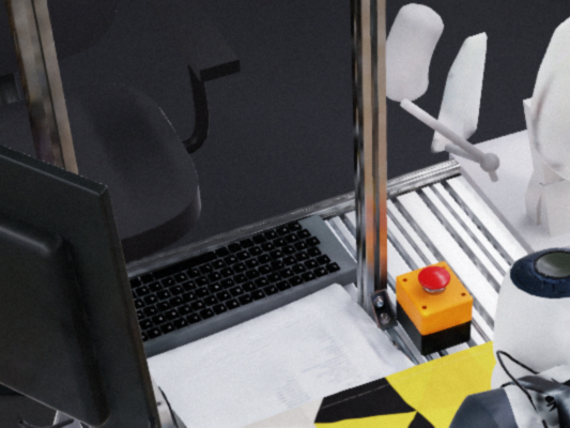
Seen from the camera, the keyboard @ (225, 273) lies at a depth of 6.2 feet.
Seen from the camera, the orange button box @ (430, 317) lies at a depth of 5.7 feet.
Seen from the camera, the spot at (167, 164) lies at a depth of 8.3 feet.
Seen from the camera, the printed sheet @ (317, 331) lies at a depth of 6.0 feet.
